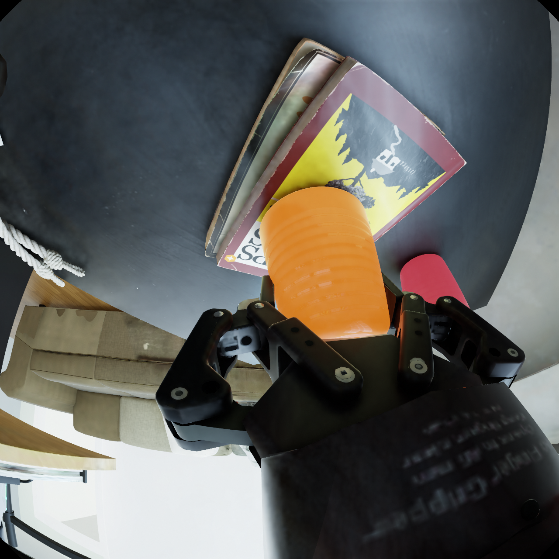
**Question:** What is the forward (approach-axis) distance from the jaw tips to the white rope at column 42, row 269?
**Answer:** 6.6 cm

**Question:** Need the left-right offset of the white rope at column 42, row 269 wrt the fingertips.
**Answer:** 30.9 cm left

